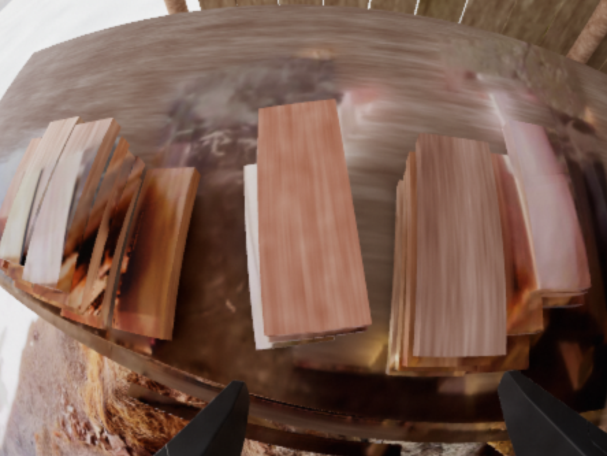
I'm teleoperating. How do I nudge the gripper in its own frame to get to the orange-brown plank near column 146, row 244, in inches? The hand-frame displacement from the fingertips to the orange-brown plank near column 146, row 244 is 9.0 inches left, 1.8 inches down and 8.2 inches forward.
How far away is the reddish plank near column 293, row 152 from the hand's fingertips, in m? The gap between the jaw tips and the reddish plank near column 293, row 152 is about 0.203 metres.
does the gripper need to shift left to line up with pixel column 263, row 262 Yes.
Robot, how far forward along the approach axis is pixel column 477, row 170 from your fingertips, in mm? Only counting the approach direction, pixel column 477, row 170 is forward of the fingertip plane by 201 millimetres.
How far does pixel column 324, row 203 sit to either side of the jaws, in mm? Taken left-right from the claw, pixel column 324, row 203 is located 24 millimetres left.
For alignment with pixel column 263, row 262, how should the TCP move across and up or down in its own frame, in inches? To center pixel column 263, row 262 on the tool axis, the gripper moves 2.6 inches left and 0.7 inches down.
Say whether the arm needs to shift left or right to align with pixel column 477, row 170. In the photo, pixel column 477, row 170 is found to the right of the gripper.
